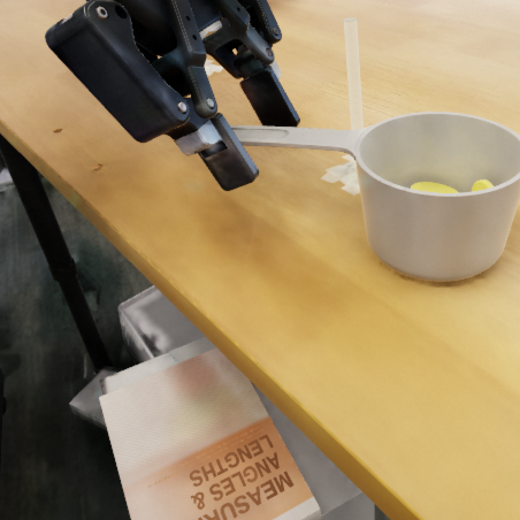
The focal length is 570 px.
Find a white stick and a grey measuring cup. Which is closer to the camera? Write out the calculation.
White stick: at (354, 116), depth ≈ 35.4 cm
Grey measuring cup: at (474, 232), depth ≈ 26.0 cm
Comparison: 26.0 < 35.4
Closer to the camera: grey measuring cup
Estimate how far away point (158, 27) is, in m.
0.253
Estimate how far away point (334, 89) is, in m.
0.494
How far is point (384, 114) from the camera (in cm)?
44.8
